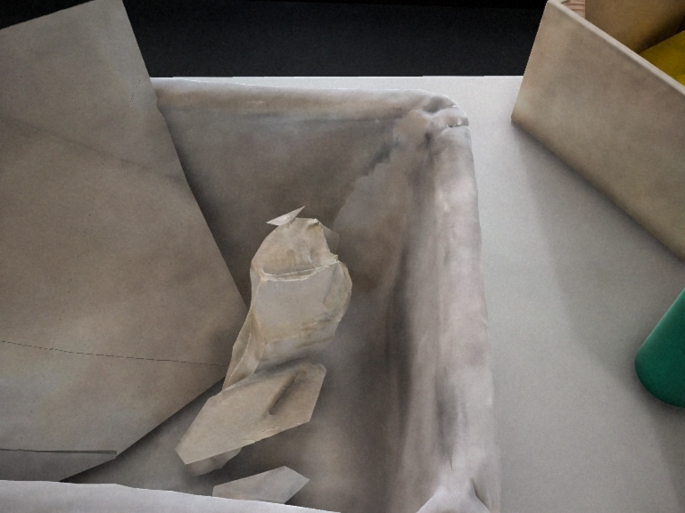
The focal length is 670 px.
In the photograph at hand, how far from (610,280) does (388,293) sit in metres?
0.107

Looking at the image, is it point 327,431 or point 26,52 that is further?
point 327,431

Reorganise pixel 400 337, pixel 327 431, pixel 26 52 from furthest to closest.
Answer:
pixel 327 431, pixel 400 337, pixel 26 52

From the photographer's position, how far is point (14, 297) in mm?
182

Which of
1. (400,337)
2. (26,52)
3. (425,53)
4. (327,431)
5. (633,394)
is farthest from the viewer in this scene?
(425,53)

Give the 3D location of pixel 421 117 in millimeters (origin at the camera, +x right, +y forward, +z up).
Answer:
(24, 202, 42)

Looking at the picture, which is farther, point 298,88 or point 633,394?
point 633,394

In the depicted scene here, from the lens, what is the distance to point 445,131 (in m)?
0.196

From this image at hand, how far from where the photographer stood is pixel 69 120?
18.9cm

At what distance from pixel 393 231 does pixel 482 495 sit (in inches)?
4.50

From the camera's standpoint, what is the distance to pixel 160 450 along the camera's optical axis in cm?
21.3

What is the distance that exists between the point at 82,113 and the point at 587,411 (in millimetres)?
193

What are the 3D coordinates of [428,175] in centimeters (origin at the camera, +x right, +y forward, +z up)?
(2.5, 19.3, 2.3)

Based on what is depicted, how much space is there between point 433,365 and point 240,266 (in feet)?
0.368

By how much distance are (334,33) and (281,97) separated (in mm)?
657

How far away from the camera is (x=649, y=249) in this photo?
29.0 cm

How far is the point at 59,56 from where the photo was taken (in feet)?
0.594

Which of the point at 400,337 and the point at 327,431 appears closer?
the point at 400,337

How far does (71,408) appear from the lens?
19.5 cm

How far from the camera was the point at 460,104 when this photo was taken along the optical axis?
34.6 centimetres

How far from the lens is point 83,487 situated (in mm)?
129

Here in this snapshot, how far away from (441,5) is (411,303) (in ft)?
2.502

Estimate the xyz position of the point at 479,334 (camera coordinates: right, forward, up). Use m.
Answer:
(0.031, 0.153, -0.018)
